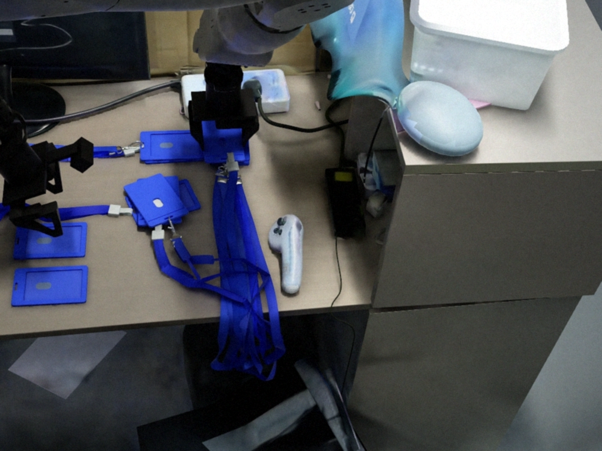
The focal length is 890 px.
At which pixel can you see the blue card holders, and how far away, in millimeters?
(161,204), 1448 millimeters

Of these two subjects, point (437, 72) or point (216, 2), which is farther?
point (437, 72)

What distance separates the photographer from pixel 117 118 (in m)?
1.59

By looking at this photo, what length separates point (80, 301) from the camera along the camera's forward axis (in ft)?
4.38

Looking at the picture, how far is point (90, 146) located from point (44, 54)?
0.29 meters

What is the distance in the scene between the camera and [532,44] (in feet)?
3.60

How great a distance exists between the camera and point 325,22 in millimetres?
1259

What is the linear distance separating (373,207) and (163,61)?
0.49 meters

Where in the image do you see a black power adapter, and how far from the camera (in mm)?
[337, 186], 1474 mm

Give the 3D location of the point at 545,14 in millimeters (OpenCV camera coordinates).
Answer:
(335, -289, 1213)

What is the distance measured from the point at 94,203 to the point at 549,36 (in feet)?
2.49

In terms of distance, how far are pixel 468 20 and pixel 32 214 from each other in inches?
27.32

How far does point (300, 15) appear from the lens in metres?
0.98

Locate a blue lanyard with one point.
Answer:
[171, 271]

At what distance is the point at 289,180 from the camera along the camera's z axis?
4.994 ft

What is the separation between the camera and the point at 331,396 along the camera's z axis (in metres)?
1.64

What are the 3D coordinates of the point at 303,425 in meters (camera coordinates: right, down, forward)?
(0.005, 0.376, 1.664)

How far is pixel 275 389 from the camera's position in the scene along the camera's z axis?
1708 mm

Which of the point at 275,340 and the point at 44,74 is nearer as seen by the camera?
the point at 275,340

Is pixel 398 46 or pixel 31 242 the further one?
pixel 31 242
